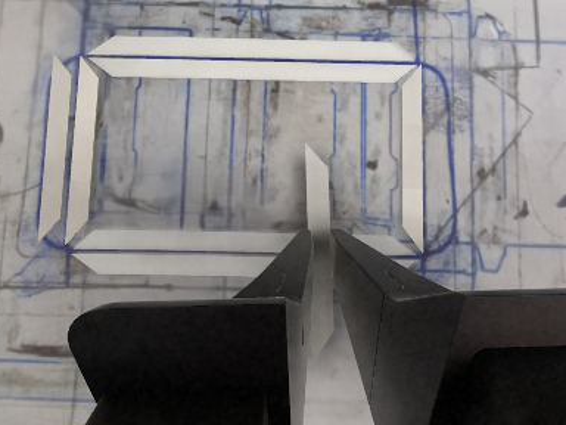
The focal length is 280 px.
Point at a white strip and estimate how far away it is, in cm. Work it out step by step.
Position in the image: (83, 106)
Opposite edges: (76, 232), (89, 67)
Size in the image = √((89 − 76)² + (232 − 67)²) = 166 px
True size ≈ 7.8 cm
Distance from the camera = focal length × true size / size in the image = 280 × 7.8 / 166 = 13.2 cm
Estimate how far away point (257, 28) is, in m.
0.133
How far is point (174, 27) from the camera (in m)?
0.133
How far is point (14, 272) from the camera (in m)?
0.124
